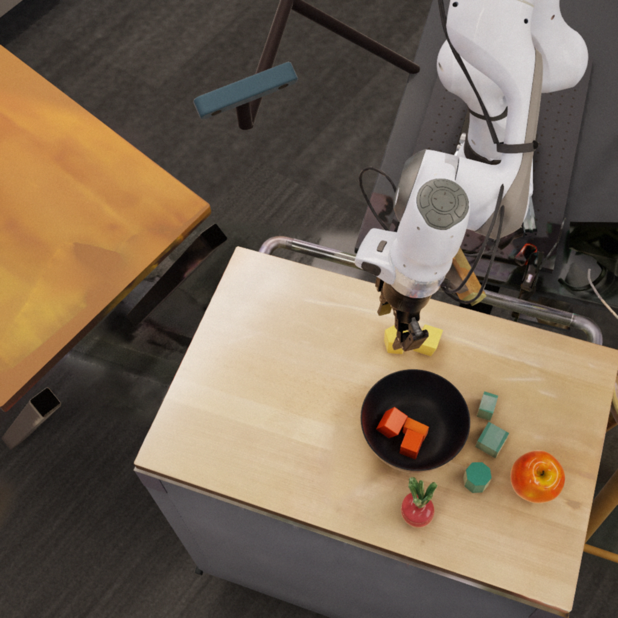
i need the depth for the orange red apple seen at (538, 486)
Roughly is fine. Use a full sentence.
The orange red apple seen at (538, 486) appears at a camera distance of 4 ft.
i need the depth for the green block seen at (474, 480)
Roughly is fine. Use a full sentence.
The camera sees the green block seen at (474, 480) at a depth of 4 ft.
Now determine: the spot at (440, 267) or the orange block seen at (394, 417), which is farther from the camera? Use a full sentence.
From the camera's viewpoint, the farther of the spot at (440, 267) and the orange block seen at (394, 417) is the orange block seen at (394, 417).
